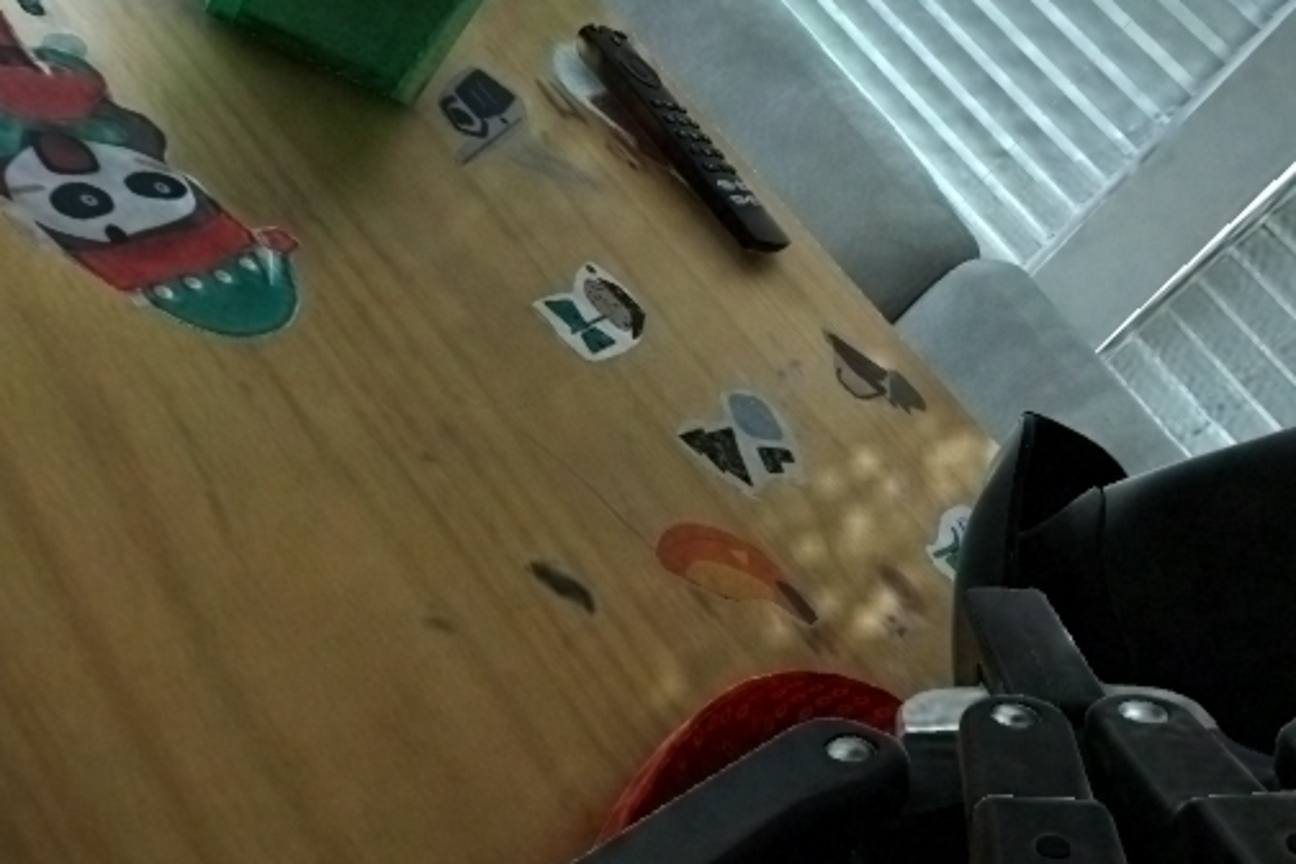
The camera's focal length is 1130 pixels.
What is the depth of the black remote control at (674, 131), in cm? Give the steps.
Actual span ≈ 15.6 cm
Edges: (584, 25), (775, 251)
Span in pixels = √((775 - 584)² + (251 - 25)²) = 296 px
Distance = focal length × actual span / span in pixels = 1130 × 15.6 / 296 = 59.6 cm
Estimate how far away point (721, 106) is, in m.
1.657
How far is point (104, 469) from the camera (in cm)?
24.8
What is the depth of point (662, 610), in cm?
33.7
